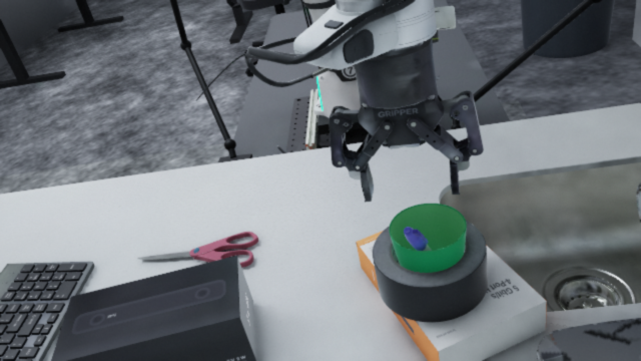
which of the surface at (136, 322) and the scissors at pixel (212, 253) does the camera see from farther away the scissors at pixel (212, 253)
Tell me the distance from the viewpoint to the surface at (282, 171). 96.7 centimeters
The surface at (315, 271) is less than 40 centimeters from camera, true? no
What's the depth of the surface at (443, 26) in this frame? 58.3 centimeters
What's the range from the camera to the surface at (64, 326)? 63.8 centimeters
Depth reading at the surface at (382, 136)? 57.2 centimeters
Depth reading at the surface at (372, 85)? 53.3 centimeters
